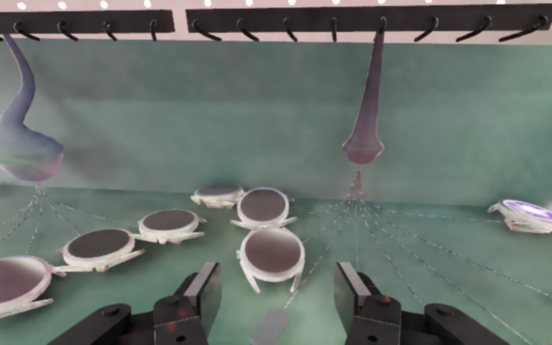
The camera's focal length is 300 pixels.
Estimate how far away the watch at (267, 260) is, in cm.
21.0
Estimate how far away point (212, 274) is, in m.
0.130
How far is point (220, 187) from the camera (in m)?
0.294
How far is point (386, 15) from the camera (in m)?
0.205
